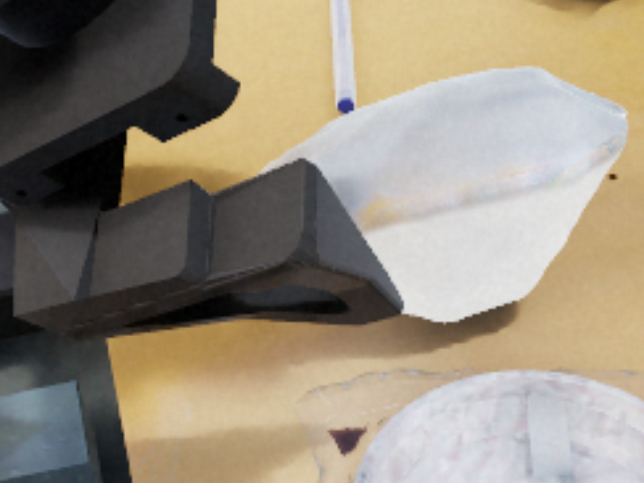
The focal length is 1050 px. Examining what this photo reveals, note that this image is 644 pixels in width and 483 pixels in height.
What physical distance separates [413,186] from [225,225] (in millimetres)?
90

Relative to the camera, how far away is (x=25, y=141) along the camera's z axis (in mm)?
196

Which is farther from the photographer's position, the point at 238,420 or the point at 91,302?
the point at 238,420

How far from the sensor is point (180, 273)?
18.9 centimetres

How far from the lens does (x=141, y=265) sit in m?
0.197

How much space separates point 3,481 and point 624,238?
0.400 metres

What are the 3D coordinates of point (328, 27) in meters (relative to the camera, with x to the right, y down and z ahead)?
(0.002, -0.093, 0.462)

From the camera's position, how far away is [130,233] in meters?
0.203

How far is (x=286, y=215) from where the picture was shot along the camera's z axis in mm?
187

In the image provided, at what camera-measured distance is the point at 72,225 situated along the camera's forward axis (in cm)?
21.1

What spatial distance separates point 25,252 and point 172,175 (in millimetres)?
187

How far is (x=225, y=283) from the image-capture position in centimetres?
19.1

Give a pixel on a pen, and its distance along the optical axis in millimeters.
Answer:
(339, 11), 458 millimeters

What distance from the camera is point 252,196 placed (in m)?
0.195

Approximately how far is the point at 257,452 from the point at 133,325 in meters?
0.103

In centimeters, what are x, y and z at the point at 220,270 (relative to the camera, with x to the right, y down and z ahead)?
(-1.9, 0.5, 19.3)
